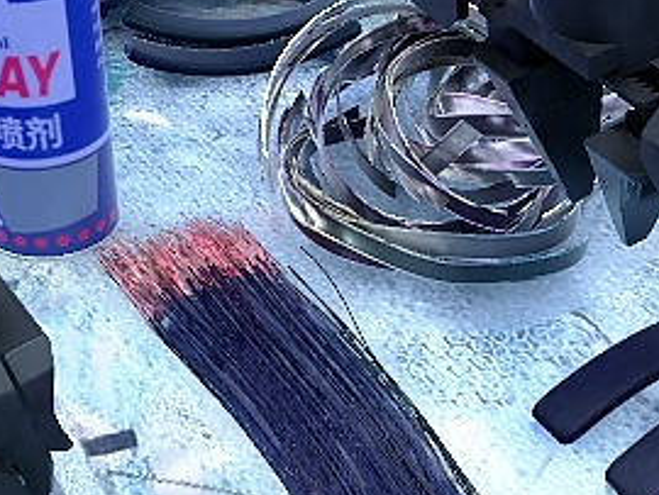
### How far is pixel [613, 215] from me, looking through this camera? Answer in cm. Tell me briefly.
Estimated at 55.2 centimeters.

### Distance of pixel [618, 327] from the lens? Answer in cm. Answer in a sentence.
Its depth is about 66.6 centimeters.

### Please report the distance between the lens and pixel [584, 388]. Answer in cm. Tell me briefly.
Depth: 60.5 centimeters.

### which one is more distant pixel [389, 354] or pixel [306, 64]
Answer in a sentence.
I think pixel [306, 64].

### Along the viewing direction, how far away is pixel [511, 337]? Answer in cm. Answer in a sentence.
That's 66.1 centimeters.

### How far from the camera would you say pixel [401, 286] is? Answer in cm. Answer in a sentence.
It's about 69.3 centimeters away.

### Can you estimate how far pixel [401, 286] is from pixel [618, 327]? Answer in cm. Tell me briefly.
Around 10.5 centimeters, point to point.

